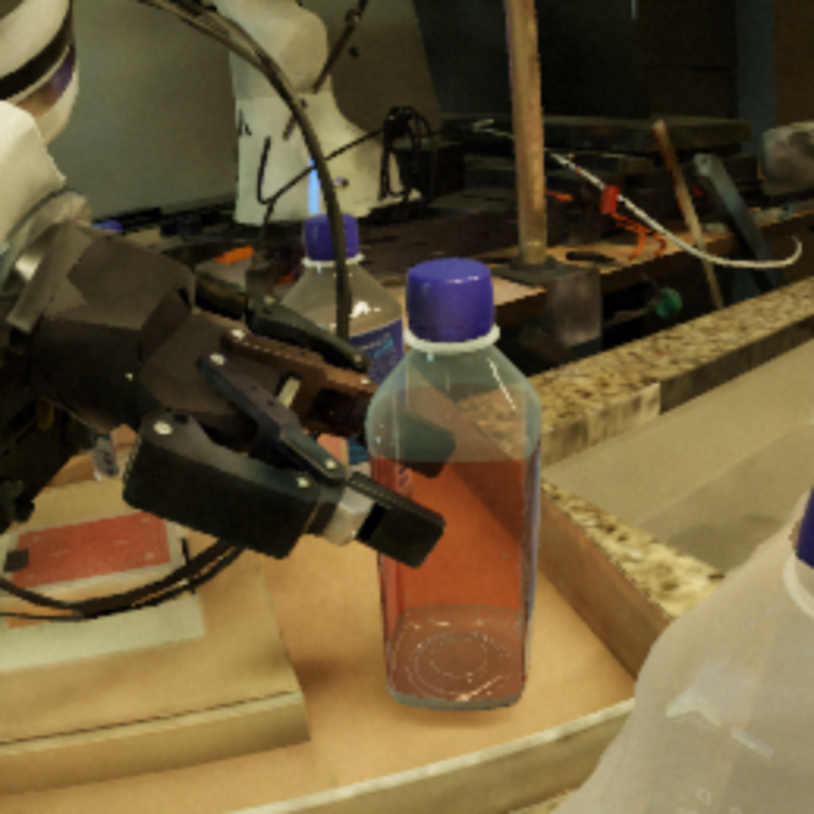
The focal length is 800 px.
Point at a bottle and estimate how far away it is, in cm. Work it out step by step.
Position in the image: (451, 438)
Endpoints: (377, 484), (539, 484)
Apparent span = 539 - 377 = 162 px
True span ≈ 5.6 cm
Distance from the camera = focal length · true span / apparent span = 800 · 5.6 / 162 = 27.7 cm
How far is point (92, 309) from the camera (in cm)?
26.5
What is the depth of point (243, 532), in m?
0.248
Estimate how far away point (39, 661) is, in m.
0.329
